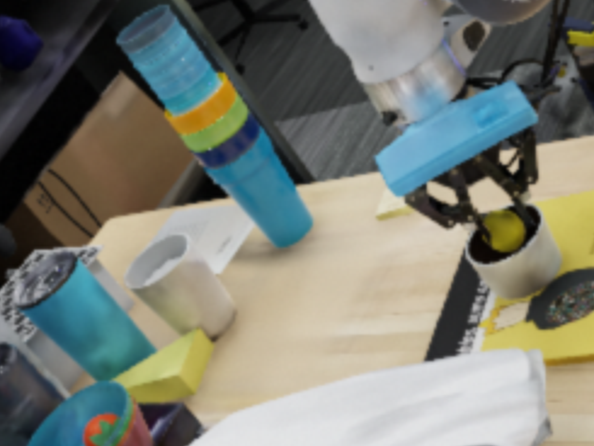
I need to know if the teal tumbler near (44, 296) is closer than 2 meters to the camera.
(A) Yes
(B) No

A

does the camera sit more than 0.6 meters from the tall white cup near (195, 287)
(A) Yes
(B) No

A

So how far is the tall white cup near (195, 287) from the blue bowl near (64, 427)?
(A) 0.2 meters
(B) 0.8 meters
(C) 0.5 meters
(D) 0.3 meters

A

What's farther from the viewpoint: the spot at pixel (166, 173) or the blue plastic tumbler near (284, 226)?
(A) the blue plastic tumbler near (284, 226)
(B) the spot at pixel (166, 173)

B

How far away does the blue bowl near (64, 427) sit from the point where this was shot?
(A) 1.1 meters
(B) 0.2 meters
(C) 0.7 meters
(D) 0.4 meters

A

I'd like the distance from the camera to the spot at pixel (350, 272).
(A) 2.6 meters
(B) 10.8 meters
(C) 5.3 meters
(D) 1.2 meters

D

